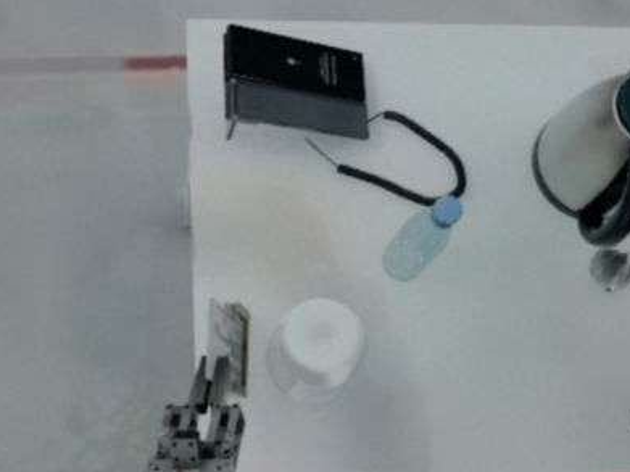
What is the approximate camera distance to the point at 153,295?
2035 mm

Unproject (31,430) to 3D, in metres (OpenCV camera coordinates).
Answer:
(-0.510, 0.351, 1.941)

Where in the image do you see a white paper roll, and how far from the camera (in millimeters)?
(305,337), 1161 millimeters

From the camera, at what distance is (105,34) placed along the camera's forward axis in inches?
85.15

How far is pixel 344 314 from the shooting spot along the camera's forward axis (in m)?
1.17

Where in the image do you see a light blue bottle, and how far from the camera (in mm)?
[406, 248], 1180 mm

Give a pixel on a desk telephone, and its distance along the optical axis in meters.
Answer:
(306, 68), 1.295 meters

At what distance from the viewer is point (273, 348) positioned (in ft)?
3.87

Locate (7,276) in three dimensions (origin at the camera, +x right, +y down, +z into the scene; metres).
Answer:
(-0.575, 0.074, 2.008)

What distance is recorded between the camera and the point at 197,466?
1.01m

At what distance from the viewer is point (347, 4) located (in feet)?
7.41

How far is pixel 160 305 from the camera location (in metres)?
2.03

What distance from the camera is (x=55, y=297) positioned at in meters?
2.01
